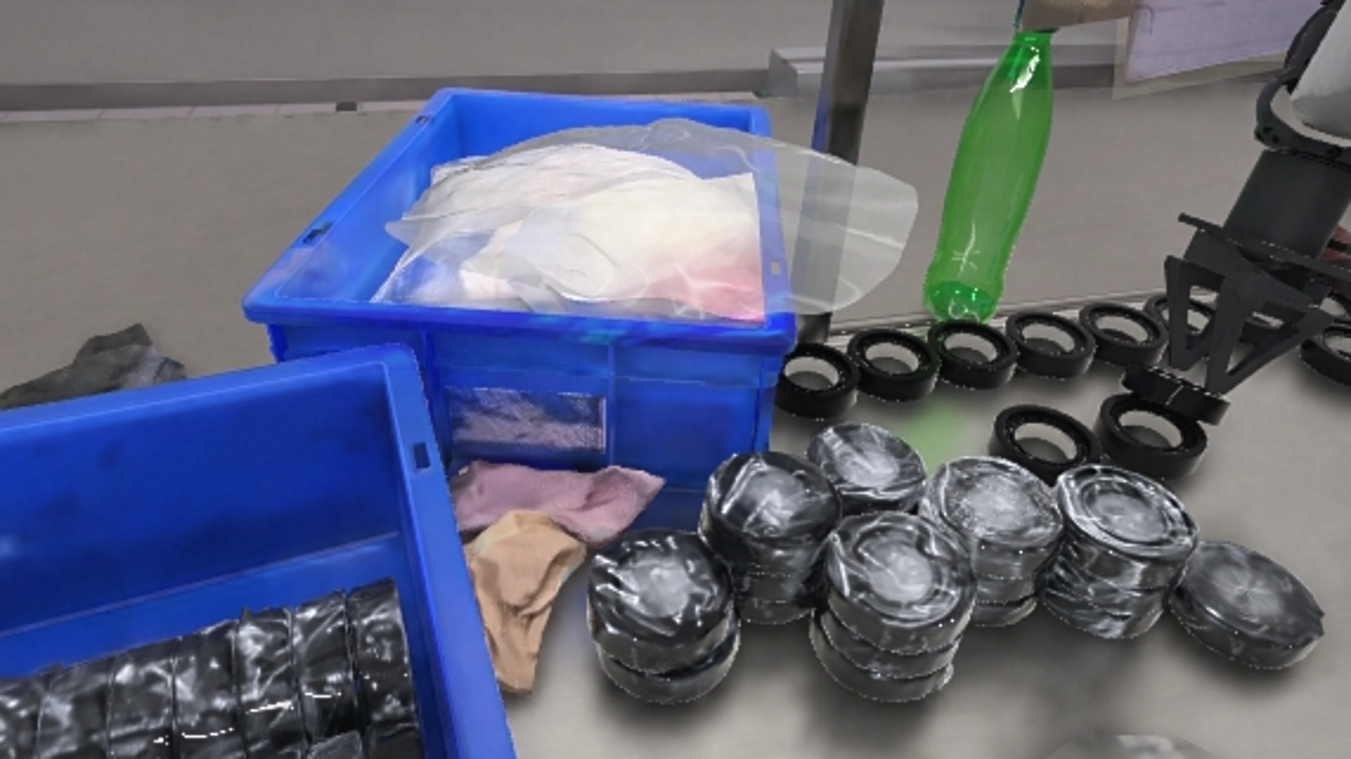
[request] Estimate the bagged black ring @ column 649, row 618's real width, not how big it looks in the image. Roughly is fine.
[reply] 7 cm
